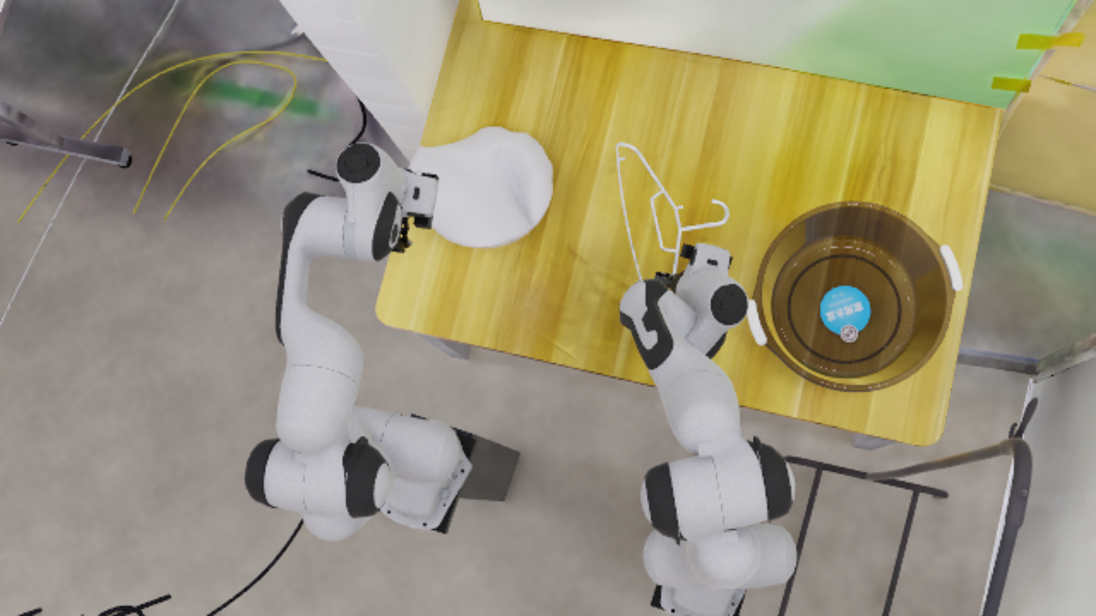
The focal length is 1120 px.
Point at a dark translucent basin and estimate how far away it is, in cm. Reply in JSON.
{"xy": [836, 264], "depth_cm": 231.4}
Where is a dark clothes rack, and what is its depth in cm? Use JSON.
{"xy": [1018, 495], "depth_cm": 149.7}
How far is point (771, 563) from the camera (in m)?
1.838
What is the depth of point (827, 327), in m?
2.291
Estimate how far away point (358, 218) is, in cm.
171.7
